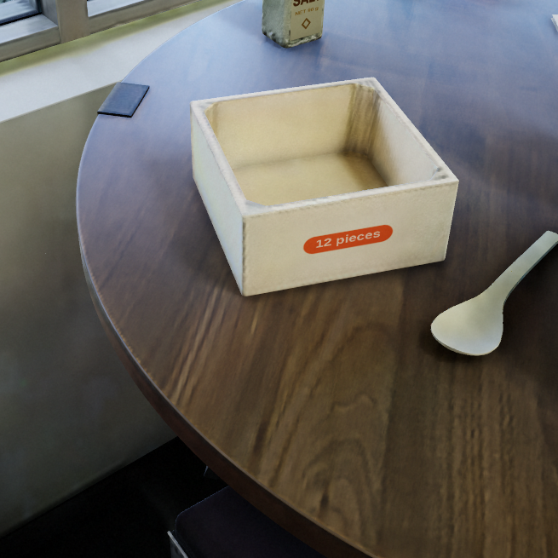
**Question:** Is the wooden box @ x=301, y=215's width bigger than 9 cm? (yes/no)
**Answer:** yes

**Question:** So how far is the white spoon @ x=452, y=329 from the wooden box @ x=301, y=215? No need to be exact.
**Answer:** 11 cm

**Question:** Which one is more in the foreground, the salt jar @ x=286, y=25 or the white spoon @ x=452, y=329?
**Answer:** the white spoon

